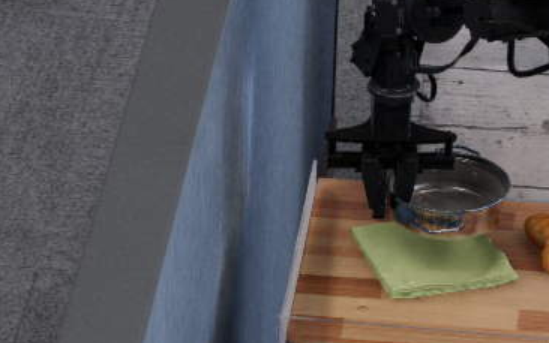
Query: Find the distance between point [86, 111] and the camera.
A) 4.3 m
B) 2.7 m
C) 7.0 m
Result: A)
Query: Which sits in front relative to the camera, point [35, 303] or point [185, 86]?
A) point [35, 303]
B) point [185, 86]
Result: B)
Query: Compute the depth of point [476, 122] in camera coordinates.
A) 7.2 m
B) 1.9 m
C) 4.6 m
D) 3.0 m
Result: D)
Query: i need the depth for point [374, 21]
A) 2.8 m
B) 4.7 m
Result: A)
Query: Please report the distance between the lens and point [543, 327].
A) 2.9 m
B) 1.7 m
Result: A)
